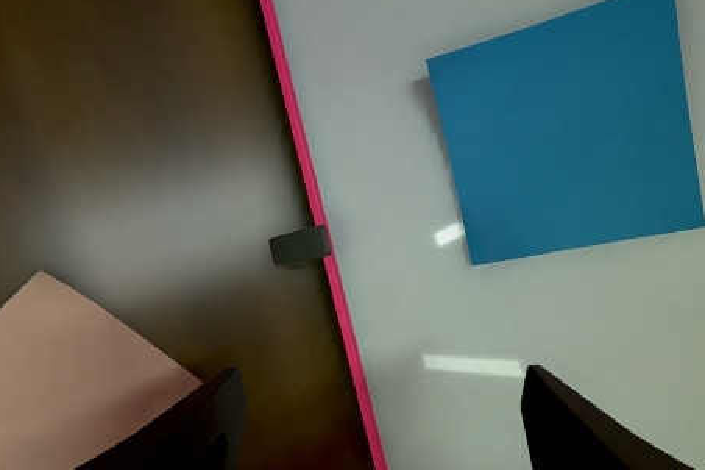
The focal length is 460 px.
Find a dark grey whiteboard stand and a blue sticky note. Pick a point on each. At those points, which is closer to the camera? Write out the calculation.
Dark grey whiteboard stand: at (312, 247), depth ≈ 17.6 cm
Blue sticky note: at (551, 139), depth ≈ 15.6 cm
Depths: 15.6 < 17.6
Closer to the camera: blue sticky note
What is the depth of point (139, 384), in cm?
18.4
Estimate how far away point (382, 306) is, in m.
0.189
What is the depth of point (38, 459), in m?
0.167
